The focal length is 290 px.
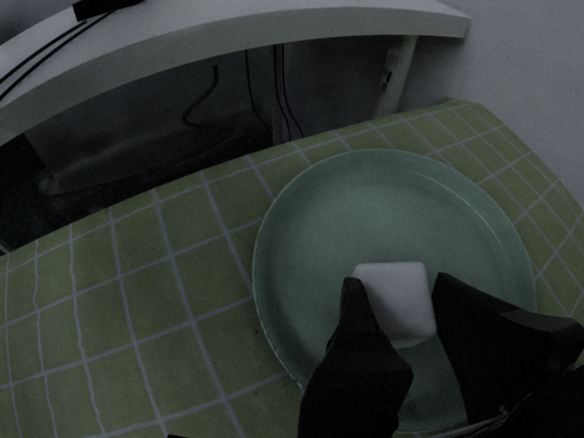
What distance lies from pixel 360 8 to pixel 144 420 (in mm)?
366

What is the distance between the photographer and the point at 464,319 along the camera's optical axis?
90 millimetres

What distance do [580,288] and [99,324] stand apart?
1.218ft

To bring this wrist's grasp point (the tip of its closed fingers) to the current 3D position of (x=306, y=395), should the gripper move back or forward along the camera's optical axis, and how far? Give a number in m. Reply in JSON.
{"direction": "back", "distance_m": 0.070}

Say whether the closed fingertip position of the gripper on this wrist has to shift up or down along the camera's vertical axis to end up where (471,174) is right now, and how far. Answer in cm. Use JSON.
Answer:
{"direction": "up", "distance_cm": 7.1}

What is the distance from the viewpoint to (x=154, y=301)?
0.516 feet

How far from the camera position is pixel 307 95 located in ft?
2.720

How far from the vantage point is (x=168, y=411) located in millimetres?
121

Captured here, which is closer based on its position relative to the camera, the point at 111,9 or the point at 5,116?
the point at 5,116

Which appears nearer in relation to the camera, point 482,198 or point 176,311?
point 176,311

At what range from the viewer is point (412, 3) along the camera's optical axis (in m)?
0.268

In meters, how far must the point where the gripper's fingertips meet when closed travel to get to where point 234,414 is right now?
0.101

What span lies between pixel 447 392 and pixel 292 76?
939 mm

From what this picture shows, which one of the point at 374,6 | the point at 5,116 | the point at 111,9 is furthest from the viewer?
the point at 111,9

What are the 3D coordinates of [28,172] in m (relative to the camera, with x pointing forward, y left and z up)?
(1.116, 1.451, 0.259)

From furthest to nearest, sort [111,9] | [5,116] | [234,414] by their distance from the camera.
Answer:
[111,9]
[5,116]
[234,414]

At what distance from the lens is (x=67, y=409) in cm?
11.1

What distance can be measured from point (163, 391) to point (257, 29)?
0.273 metres

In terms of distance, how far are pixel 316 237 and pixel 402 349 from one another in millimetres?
86

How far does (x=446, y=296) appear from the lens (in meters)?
0.104

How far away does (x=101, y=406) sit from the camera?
0.383ft

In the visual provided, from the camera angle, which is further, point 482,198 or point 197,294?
point 482,198

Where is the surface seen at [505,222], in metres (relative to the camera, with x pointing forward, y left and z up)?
(0.172, -0.156, -0.002)

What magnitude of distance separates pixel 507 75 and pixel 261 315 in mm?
405

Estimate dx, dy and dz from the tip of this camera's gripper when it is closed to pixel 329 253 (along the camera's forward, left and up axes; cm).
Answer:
(5.5, 2.0, 1.0)

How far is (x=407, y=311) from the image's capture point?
106mm

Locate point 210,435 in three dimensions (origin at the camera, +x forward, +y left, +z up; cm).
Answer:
(11.6, 4.2, -11.2)
